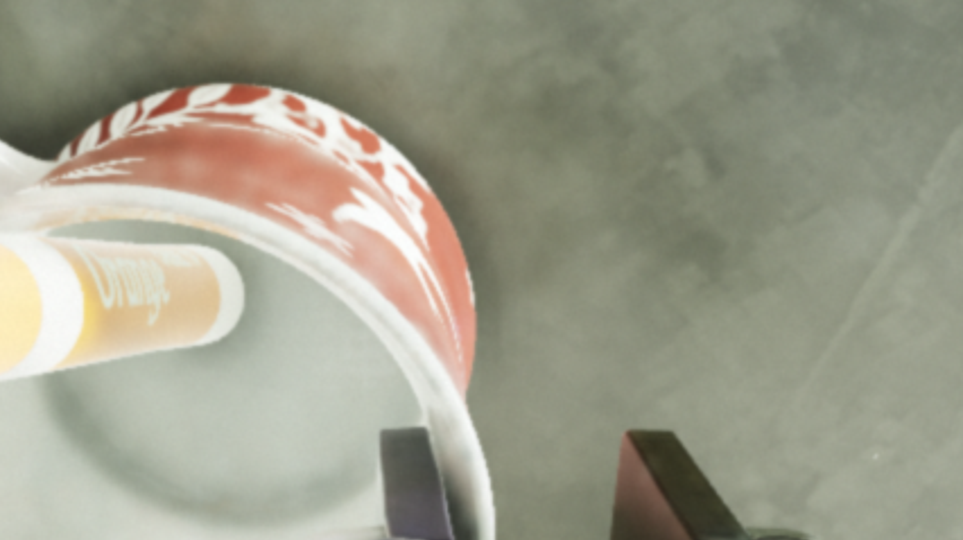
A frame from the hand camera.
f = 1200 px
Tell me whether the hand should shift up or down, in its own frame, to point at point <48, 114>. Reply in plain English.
To aim directly at point <48, 114>, the end effector must shift, in its own frame, up.
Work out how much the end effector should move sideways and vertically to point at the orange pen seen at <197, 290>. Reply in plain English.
For the TCP to aim directly at the orange pen seen at <197, 290>, the required in-plane correction is 1.9 inches left and 0.8 inches up.
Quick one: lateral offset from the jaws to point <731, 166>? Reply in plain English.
The arm's lateral step to align the jaws with point <731, 166> is 1.8 inches right.
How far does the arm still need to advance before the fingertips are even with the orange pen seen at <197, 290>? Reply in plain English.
Depth-wise, along the approach, the orange pen seen at <197, 290> lies in front of the fingers by 1.3 inches.
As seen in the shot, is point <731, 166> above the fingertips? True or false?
True.
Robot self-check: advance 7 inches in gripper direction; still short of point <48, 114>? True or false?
False
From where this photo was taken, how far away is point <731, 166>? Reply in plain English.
In camera coordinates, point <731, 166> has a depth of 8.6 inches.
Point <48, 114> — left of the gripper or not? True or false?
True
